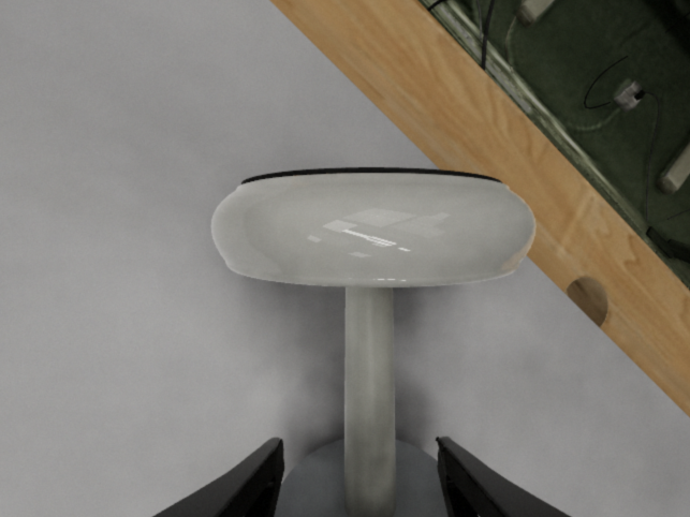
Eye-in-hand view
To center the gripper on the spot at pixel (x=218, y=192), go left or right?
Left.
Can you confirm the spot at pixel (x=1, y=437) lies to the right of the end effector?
no
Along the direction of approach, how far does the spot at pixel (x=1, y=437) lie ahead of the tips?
1.0 inches.
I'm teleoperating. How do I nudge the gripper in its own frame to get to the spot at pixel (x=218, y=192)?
Left: 3.2 inches, up: 4.2 inches, forward: 2.5 inches.
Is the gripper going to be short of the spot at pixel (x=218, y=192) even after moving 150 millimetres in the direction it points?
no
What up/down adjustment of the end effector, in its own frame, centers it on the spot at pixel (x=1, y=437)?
Down: 0.5 inches.
